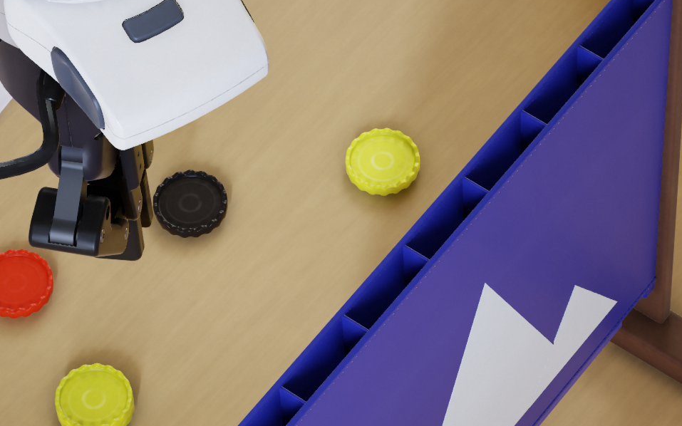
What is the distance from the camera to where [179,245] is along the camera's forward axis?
152.0 cm

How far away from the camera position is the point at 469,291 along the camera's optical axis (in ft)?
4.142

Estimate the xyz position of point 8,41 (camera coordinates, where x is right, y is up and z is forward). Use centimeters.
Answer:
(-12.0, 6.2, 128.5)

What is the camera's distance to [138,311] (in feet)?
4.927

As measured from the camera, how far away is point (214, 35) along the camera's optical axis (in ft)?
4.118

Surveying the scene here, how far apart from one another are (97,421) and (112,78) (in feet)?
0.836

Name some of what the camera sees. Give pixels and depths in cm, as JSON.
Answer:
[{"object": "blue gameboard", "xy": [582, 273], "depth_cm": 135.9}, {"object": "red disc", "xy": [18, 284], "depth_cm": 150.7}, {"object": "yellow disc", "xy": [385, 162], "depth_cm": 153.4}]

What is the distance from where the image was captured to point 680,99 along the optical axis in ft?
4.401

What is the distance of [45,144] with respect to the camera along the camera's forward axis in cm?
127.9

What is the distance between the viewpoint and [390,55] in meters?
1.571

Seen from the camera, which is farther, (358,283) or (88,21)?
(358,283)

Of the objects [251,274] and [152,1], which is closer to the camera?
[152,1]

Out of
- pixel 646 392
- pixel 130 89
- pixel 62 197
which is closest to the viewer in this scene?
pixel 130 89

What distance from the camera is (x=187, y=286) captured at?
150.8cm

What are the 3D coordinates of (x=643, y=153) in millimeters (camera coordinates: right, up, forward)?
(114, 22, 1347)

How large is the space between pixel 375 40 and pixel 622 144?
0.275m

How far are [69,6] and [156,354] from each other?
272 mm

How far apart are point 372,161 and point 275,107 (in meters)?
0.054
